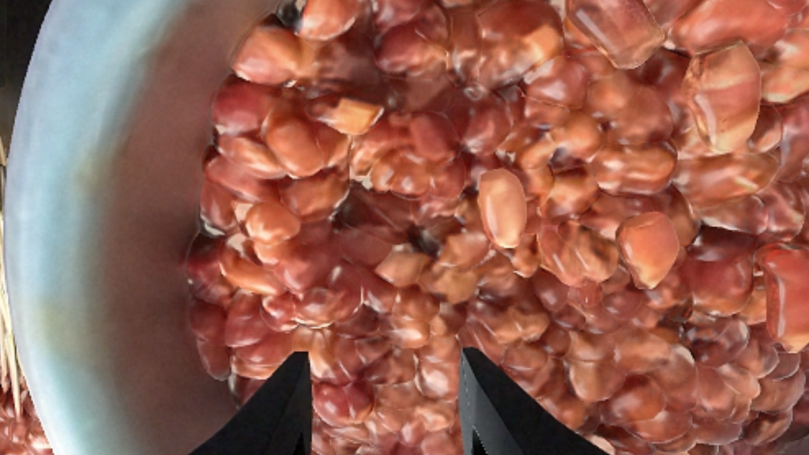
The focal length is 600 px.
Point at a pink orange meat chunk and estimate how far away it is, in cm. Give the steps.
Location: (731, 112)
Opposite edges: (706, 47), (746, 141)
Size in pixels = √((746 - 706)² + (141 - 47)²) = 102 px
Real size ≈ 3.6 cm
Distance = focal length · real size / size in pixels = 600 · 3.6 / 102 = 21.2 cm
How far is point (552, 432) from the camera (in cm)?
7.5
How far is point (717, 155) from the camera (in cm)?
22.2
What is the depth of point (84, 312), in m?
0.209
